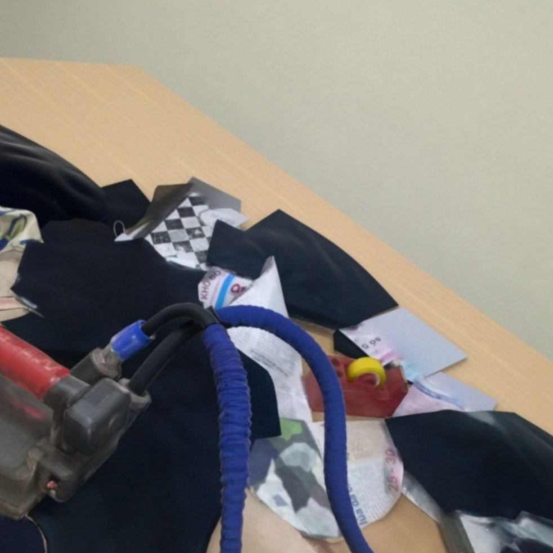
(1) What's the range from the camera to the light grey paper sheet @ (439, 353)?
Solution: It's 86.2 centimetres away.
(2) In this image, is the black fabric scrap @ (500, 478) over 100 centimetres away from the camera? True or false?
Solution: false
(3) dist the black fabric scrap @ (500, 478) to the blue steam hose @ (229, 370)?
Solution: It comes to 42.9 centimetres.
